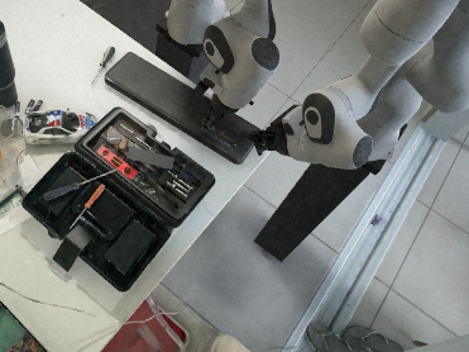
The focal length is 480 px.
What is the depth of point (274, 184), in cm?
217.2
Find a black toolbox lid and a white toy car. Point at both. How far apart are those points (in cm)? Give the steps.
Black toolbox lid: at (113, 232), depth ≈ 106.7 cm
White toy car: at (77, 124), depth ≈ 122.8 cm
Gap across the image ≈ 26.9 cm
Depth gap = 122.8 - 106.7 = 16.1 cm
Distance = sqrt(gap across the image^2 + depth gap^2) = sqrt(26.9^2 + 16.1^2) = 31.3 cm
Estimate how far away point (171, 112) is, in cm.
130.4
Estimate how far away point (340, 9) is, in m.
2.85
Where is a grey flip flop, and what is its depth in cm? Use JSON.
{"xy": [326, 345], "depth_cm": 179.3}
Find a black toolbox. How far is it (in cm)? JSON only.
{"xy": [146, 137], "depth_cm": 117.0}
